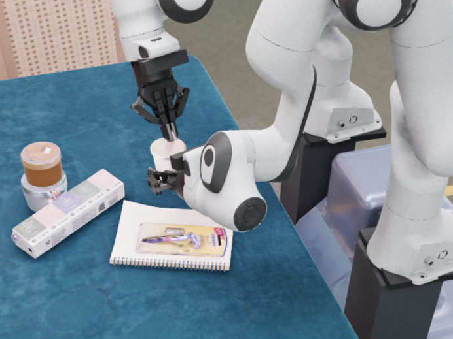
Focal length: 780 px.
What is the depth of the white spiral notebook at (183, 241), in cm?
166.9
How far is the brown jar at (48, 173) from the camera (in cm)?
166.5
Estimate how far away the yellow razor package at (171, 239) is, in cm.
163.8
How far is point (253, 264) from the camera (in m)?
1.615
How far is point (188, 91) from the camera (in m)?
1.567
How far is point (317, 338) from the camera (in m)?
1.470
